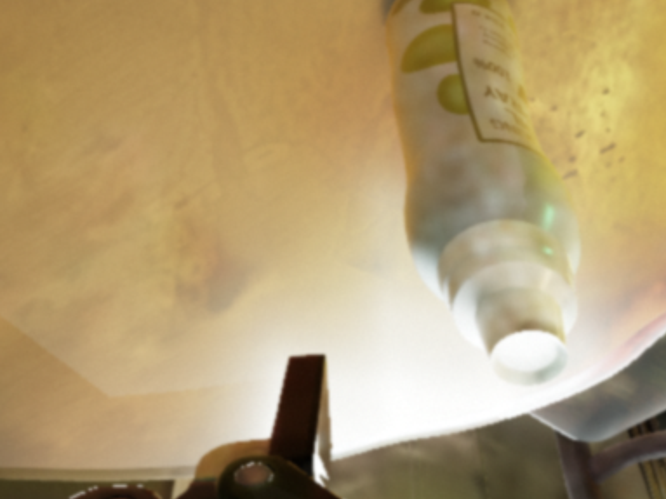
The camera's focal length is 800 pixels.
> What is the Euclidean distance from the gripper fingertips to the spray bottle at 451,98?
121 mm
> How far is the surface at 426,219 in front of your fingers, counting only the direction they point?
69 mm
> Is it a move to the right to line the TCP up with the surface at 426,219?
No
> Would the hand remain short of the surface at 409,6 following a 95 mm forward move along its axis?
Yes
> How far must I translate sideways so my jaws align with the surface at 409,6?
17 mm to the left
> How much reach is still needed along the approach axis to get level with the surface at 486,26?
164 mm
